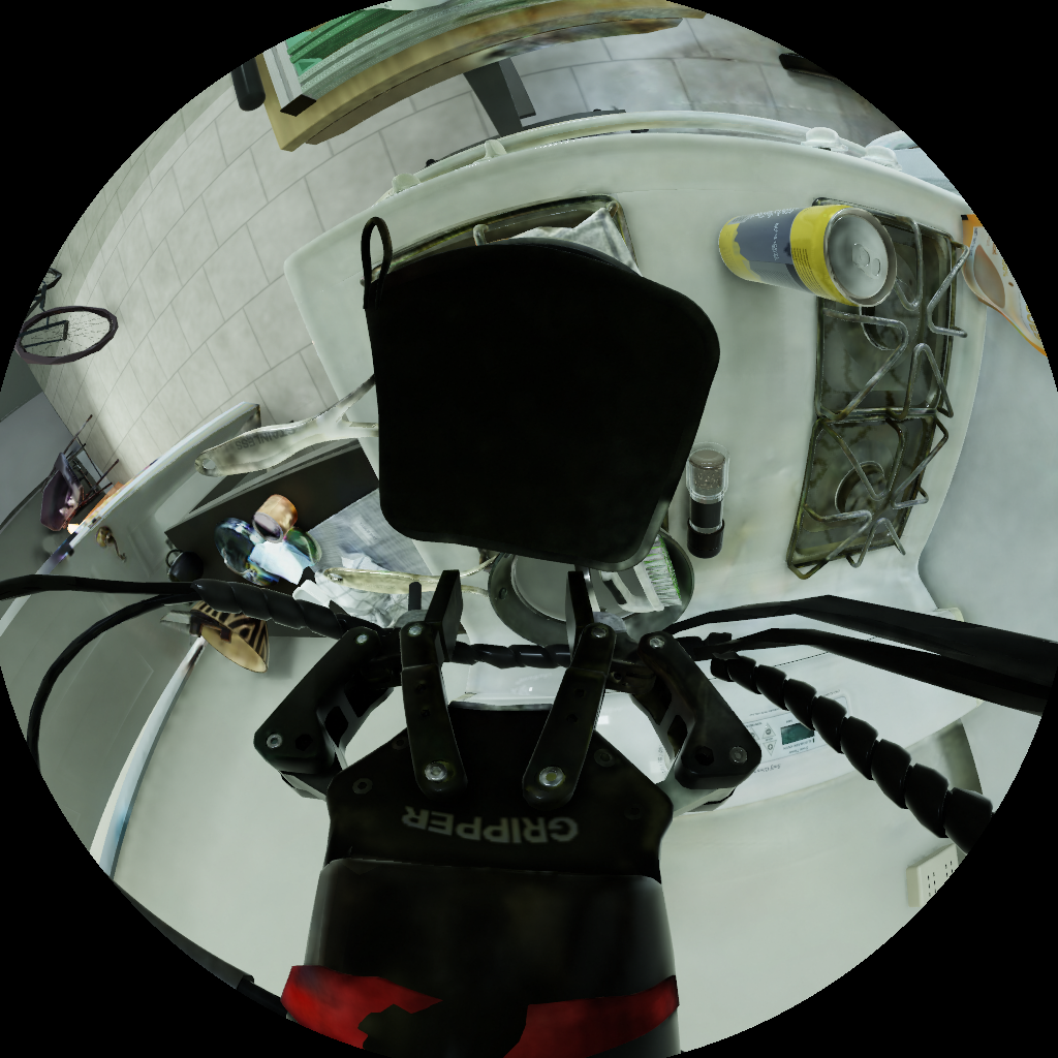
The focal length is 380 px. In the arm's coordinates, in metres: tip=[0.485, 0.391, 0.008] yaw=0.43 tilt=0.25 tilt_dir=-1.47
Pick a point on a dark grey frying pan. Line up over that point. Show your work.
Dark grey frying pan: at (502, 562)
Going straight down, the gripper lands at: (526, 490)
Gap right in the image ~ -0.030 m
Gap up in the image ~ -0.133 m
Image right, in the arm's axes = (cos(yaw), sin(yaw)) = (cos(0.43), sin(0.43)) = (0.909, 0.417)
Image up, in the arm's axes = (-sin(yaw), cos(yaw)) = (-0.417, 0.909)
Move = gap right * image right + gap up * image up = -0.030 * (0.909, 0.417) + (-0.133) * (-0.417, 0.909) = (0.028, -0.133) m
New position = tip + move = (0.485, 0.391) + (0.028, -0.133) = (0.513, 0.258) m
Distance to move = sqrt(0.028**2 + (-0.133)**2) = 0.136 m
Lined up already (within 0.02 m)? 0.136 >= 0.02, so no
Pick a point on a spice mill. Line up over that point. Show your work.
Spice mill: at (711, 461)
Going straight down, the gripper lands at: (526, 490)
Gap right in the image ~ 0.155 m
Gap up in the image ~ -0.020 m, after correcting for the viewing angle (in raw pixels, the point is above the landing spot)
Image right, in the arm's axes = (cos(yaw), sin(yaw)) = (cos(0.43), sin(0.43)) = (0.909, 0.417)
Image up, in the arm's axes = (-sin(yaw), cos(yaw)) = (-0.417, 0.909)
Move = gap right * image right + gap up * image up = 0.155 * (0.909, 0.417) + (-0.020) * (-0.417, 0.909) = (0.149, 0.046) m
New position = tip + move = (0.485, 0.391) + (0.149, 0.046) = (0.634, 0.437) m
Distance to move = sqrt(0.149**2 + 0.046**2) = 0.156 m
Lined up already (within 0.02 m)? 0.156 >= 0.02, so no
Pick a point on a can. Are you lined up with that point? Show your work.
Can: at (836, 242)
Going straight down, the gripper lands at: (526, 490)
Gap right in the image ~ 0.150 m
Gap up in the image ~ 0.170 m
Image right, in the arm's axes = (cos(yaw), sin(yaw)) = (cos(0.43), sin(0.43)) = (0.909, 0.417)
Image up, in the arm's axes = (-sin(yaw), cos(yaw)) = (-0.417, 0.909)
Move = gap right * image right + gap up * image up = 0.150 * (0.909, 0.417) + 0.170 * (-0.417, 0.909) = (0.065, 0.217) m
New position = tip + move = (0.485, 0.391) + (0.065, 0.217) = (0.550, 0.608) m
Distance to move = sqrt(0.065**2 + 0.217**2) = 0.227 m
Lined up (within 0.02 m)? 0.227 >= 0.02, so no
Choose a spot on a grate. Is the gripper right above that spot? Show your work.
Grate: at (812, 446)
Going straight down, the gripper lands at: (526, 490)
Gap right in the image ~ 0.288 m
Gap up in the image ~ -0.005 m, after correcting for the viewing angle (in raw pixels, the point is above the landing spot)
Image right, in the arm's axes = (cos(yaw), sin(yaw)) = (cos(0.43), sin(0.43)) = (0.909, 0.417)
Image up, in the arm's axes = (-sin(yaw), cos(yaw)) = (-0.417, 0.909)
Move = gap right * image right + gap up * image up = 0.288 * (0.909, 0.417) + (-0.005) * (-0.417, 0.909) = (0.264, 0.116) m
New position = tip + move = (0.485, 0.391) + (0.264, 0.116) = (0.749, 0.507) m
Distance to move = sqrt(0.264**2 + 0.116**2) = 0.288 m
Lined up (within 0.02 m)? 0.288 >= 0.02, so no
